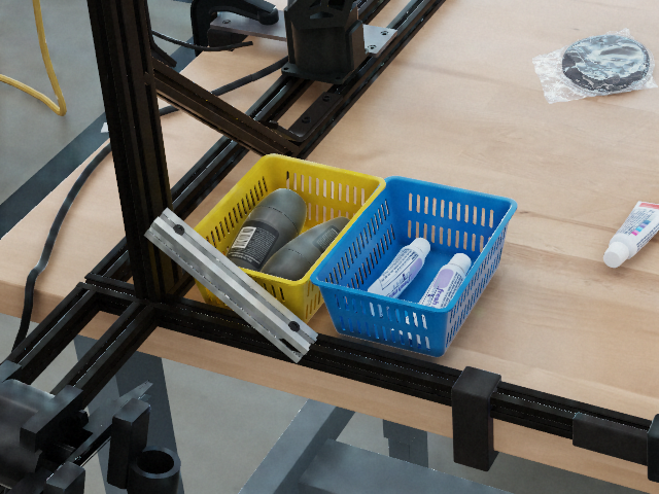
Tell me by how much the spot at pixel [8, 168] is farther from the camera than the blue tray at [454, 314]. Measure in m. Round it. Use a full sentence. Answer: The depth offset of the spot at pixel [8, 168] relative to the blue tray at [454, 314] is 1.8 metres.
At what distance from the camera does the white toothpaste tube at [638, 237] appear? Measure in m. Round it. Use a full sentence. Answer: The z-distance from the camera to the white toothpaste tube at [638, 237] is 1.3 metres.
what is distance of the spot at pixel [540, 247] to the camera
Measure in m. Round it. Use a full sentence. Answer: The z-distance from the camera to the spot at pixel [540, 247] is 1.3 metres.
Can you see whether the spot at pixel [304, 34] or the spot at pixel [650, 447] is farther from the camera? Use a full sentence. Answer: Between the spot at pixel [304, 34] and the spot at pixel [650, 447], the one lying at greater depth is the spot at pixel [304, 34].
